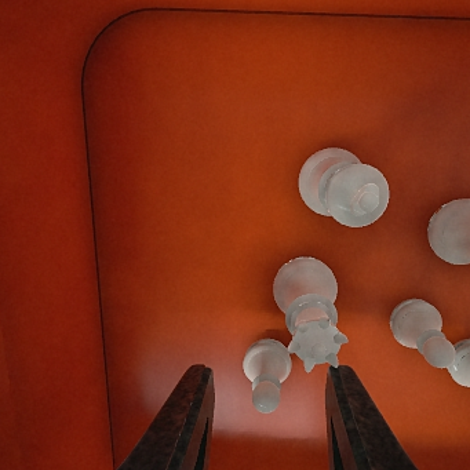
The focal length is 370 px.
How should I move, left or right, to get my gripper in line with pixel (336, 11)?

Right

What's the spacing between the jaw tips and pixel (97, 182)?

~7.9 cm

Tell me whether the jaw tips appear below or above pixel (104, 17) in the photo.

Below

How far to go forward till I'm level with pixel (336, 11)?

~5.6 cm

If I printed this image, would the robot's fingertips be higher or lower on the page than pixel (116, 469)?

Higher

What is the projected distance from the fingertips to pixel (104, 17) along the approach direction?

~5.2 cm

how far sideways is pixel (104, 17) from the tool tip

4.4 cm to the left

